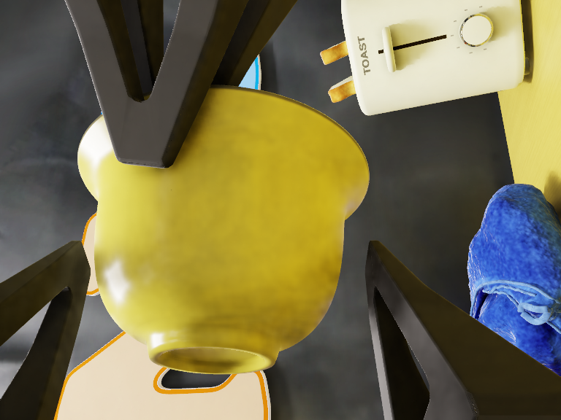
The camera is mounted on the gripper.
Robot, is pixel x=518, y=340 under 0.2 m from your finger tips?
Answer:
No
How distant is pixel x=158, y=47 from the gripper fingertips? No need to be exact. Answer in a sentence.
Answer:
From the end effector fingertips to pixel x=158, y=47 it is 0.07 m.
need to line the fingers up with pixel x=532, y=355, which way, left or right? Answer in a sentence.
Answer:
Aligning the TCP with pixel x=532, y=355 requires a shift to the right.
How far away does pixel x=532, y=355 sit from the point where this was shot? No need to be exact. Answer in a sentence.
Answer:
The range from the camera to pixel x=532, y=355 is 0.37 m.
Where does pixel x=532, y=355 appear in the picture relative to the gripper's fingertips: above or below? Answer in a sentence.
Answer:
In the picture, pixel x=532, y=355 is below the gripper's fingertips.
